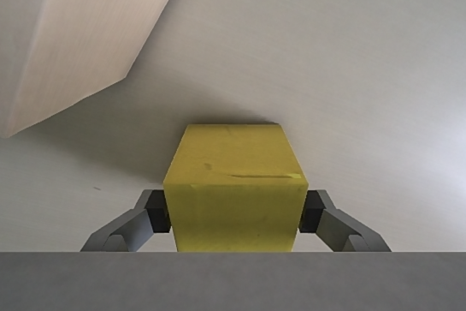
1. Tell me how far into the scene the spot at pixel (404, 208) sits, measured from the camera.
18.1 cm
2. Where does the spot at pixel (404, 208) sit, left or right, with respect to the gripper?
right
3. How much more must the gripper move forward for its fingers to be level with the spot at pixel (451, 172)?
3.7 cm
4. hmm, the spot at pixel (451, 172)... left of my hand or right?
right
